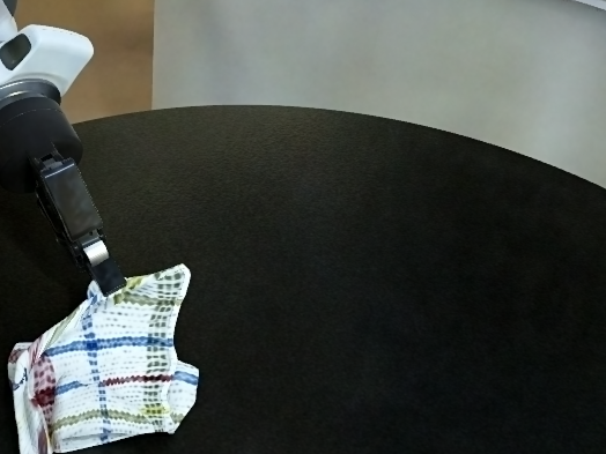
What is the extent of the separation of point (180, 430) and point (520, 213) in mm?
454

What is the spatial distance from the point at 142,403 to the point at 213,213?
259 mm

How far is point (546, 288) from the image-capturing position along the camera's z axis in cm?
84.8

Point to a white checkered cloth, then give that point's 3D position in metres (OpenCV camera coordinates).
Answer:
[95,366], at (-0.158, 0.107, 0.660)

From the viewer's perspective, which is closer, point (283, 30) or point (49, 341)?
point (49, 341)

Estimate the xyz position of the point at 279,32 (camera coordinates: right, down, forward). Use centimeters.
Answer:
(-3.8, -31.4, 140.7)

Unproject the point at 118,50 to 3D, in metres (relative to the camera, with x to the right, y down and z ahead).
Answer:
(-0.534, -0.513, 2.506)

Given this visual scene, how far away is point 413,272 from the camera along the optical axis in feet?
2.751

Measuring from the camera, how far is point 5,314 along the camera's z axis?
0.727m

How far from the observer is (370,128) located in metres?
1.014

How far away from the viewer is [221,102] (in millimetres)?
1542

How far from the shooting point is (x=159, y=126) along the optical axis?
960mm

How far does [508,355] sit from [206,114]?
0.436 m

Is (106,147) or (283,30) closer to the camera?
(106,147)

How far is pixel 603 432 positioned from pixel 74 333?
0.436 meters

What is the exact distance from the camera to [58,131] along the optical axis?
27.51 inches

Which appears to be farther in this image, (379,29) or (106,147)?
(379,29)

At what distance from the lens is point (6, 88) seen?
69.6 cm
